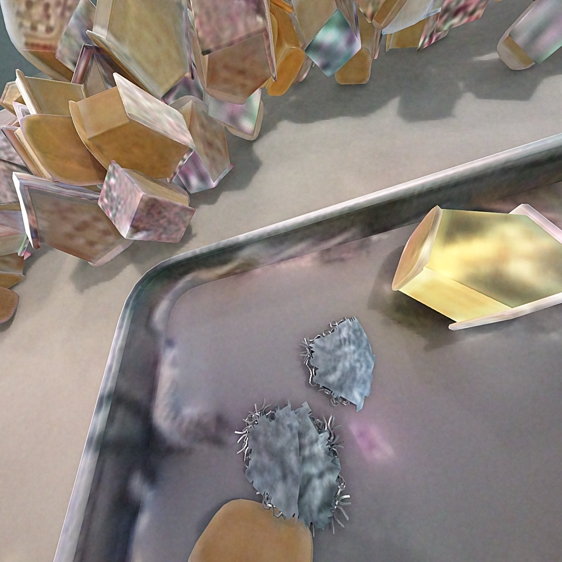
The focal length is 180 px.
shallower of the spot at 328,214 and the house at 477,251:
The house at 477,251.
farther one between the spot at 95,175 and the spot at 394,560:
The spot at 95,175.
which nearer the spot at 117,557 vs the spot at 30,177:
The spot at 117,557.
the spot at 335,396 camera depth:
0.116 meters.
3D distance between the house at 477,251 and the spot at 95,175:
0.295 meters.
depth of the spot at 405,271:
0.120 meters.
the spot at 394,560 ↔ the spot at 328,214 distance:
0.197 meters.
